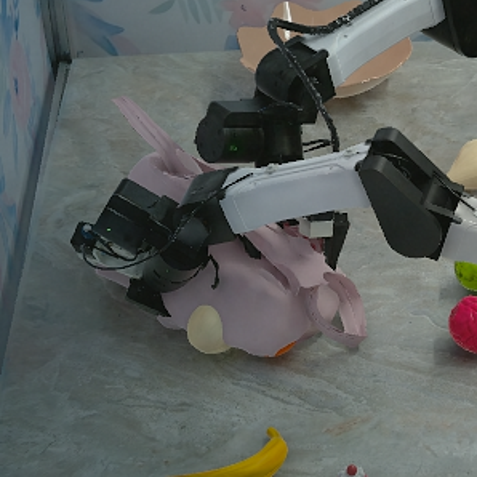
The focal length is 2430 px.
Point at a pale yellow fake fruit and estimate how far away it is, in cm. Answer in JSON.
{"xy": [208, 343], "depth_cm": 282.8}
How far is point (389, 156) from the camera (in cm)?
268.8
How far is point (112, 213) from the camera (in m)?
2.763
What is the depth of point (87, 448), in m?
2.713
